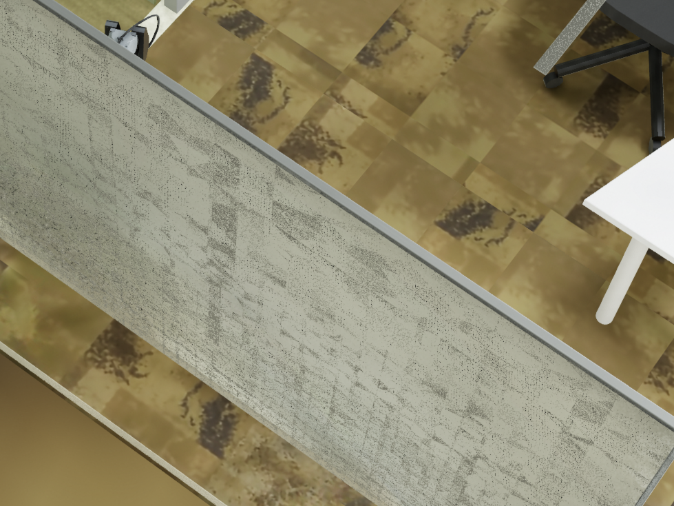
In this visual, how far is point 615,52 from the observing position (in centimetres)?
562.7

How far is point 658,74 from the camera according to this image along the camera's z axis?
5602 mm

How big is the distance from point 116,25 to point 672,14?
69.03 inches

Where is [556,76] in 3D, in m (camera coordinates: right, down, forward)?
(0.655, -0.525, 5.647)

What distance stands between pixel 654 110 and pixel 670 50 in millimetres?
349

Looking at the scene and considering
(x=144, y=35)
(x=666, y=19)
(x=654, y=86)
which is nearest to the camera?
(x=144, y=35)

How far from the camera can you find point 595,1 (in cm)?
259.4

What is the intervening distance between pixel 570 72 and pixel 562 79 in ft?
0.162

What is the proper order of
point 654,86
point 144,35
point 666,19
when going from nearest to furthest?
point 144,35, point 666,19, point 654,86

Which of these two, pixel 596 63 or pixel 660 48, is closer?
pixel 660 48

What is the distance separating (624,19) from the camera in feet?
17.285

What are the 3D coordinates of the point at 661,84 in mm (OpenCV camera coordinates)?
(959, -498, 5595)

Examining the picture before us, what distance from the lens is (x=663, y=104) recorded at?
219.62 inches

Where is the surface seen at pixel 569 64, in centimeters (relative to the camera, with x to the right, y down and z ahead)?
(69.1, -55.9, 561.8)

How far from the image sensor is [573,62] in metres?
5.620

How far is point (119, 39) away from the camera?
423.5 cm

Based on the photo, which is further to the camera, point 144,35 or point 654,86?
point 654,86

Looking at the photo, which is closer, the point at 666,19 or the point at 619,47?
the point at 666,19

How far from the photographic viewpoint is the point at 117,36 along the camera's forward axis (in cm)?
424.7

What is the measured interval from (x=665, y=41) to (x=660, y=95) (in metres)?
0.374

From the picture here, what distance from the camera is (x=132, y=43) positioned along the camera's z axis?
13.938ft

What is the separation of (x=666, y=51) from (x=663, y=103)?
0.343m

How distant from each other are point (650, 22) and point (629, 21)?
0.059 metres
